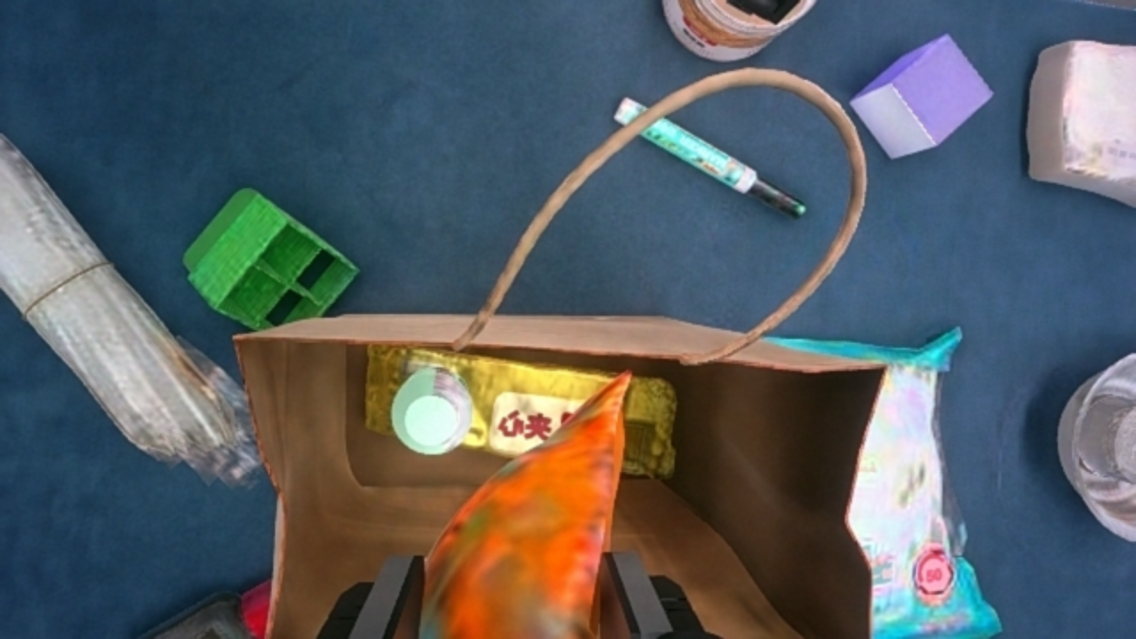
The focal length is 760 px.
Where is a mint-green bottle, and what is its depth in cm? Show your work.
Pixel: (409, 389)
Edges: (432, 367), (432, 453)
Size in the image = 453 - 367 = 86 px
Actual size ≈ 4.2 cm
Distance = focal length × actual size / size in the image = 760 × 4.2 / 86 = 37.1 cm
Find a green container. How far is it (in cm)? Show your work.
Pixel: (229, 274)
Edges: (229, 315), (301, 225)
Size in the image = √((301 - 229)² + (315 - 225)²) = 115 px
Actual size ≈ 6.4 cm
Distance = focal length × actual size / size in the image = 760 × 6.4 / 115 = 42.3 cm
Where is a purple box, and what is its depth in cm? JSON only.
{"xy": [932, 89], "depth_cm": 47.1}
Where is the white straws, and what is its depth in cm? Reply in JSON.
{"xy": [201, 432], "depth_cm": 43.2}
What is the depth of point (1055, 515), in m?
0.554
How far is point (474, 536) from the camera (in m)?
0.148
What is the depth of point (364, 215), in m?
0.472
